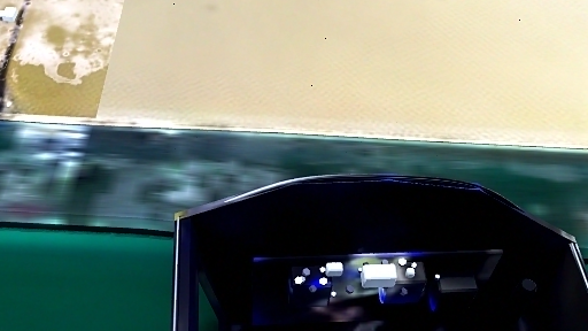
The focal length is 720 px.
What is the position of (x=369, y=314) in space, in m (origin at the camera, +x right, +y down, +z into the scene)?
(0.027, 0.053, 0.255)

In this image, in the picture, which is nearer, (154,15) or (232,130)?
(232,130)

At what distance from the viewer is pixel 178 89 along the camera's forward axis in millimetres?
320

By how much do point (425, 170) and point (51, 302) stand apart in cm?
15.6

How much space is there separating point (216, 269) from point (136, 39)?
0.149 meters

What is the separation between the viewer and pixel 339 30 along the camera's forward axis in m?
0.351

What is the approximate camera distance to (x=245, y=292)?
246 mm

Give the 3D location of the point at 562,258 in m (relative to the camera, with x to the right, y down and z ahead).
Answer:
(0.088, 0.030, 0.235)

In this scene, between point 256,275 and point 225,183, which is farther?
point 225,183

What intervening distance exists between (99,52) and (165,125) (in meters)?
0.056

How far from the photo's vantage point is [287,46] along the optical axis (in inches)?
13.44

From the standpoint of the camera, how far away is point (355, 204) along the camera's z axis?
0.706 ft

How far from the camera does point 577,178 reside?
302mm

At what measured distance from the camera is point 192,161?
29.7 centimetres

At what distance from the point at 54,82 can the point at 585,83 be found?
0.244 m

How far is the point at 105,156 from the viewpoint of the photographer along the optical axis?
0.296 metres

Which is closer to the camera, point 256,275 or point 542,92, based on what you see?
point 256,275

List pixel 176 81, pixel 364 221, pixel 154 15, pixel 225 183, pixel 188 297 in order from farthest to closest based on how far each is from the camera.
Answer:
1. pixel 154 15
2. pixel 176 81
3. pixel 225 183
4. pixel 364 221
5. pixel 188 297

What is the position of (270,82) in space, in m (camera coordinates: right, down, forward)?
(-0.011, -0.038, 0.326)

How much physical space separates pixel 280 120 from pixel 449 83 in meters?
0.082

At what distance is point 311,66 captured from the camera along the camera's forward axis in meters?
0.334

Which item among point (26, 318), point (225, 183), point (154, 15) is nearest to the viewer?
point (26, 318)

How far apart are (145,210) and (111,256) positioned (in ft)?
0.071
